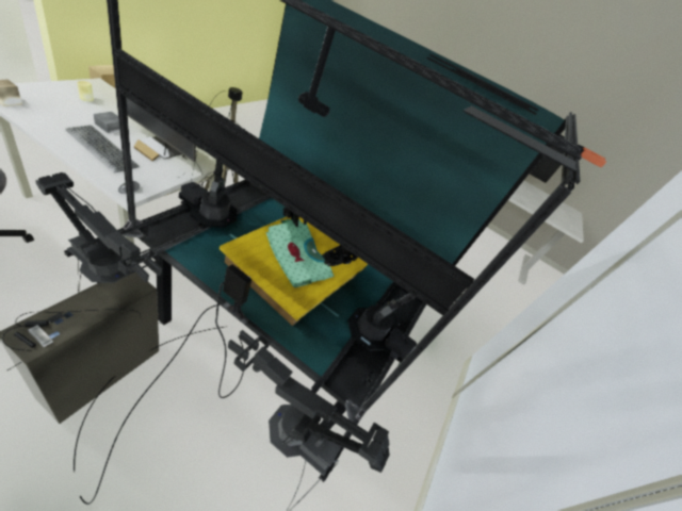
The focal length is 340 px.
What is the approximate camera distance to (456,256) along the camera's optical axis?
1548 mm

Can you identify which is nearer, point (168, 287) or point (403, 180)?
point (403, 180)

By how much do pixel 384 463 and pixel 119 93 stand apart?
133.3cm

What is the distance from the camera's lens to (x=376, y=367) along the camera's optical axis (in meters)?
1.364

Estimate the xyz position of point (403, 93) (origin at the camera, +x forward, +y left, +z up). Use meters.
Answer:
(1.384, -0.254, 0.663)

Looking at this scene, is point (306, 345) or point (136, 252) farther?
point (306, 345)

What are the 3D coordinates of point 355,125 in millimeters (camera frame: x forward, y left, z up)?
(1543, -65, 593)

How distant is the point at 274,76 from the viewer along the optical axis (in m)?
1.617

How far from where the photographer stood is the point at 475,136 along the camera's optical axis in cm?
133.5

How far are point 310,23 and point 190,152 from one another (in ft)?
2.975

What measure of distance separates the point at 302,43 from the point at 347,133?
1.384ft

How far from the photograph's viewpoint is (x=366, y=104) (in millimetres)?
1477

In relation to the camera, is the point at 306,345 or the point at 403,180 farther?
the point at 403,180

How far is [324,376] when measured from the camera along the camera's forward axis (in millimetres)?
1246

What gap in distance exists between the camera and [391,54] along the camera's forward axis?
765 mm

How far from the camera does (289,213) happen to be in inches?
58.94

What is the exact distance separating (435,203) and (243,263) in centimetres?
88.2
